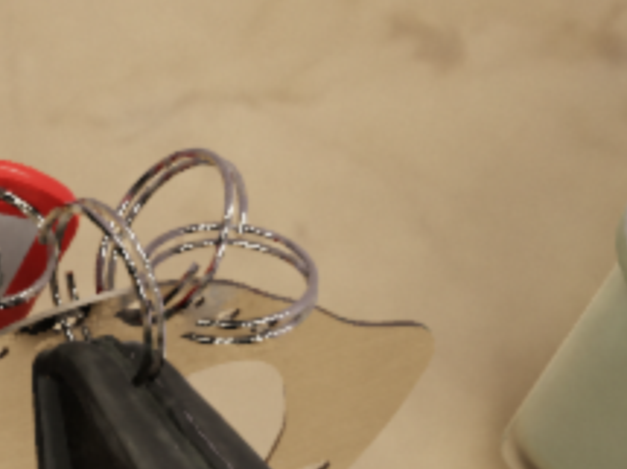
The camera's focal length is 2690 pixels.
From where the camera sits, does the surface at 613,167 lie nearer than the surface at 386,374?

No

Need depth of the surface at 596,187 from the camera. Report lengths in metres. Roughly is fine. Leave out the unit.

0.74

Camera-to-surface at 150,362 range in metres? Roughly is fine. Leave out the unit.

0.30

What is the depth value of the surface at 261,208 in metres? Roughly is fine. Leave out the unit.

0.70

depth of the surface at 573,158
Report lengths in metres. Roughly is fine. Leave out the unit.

0.74

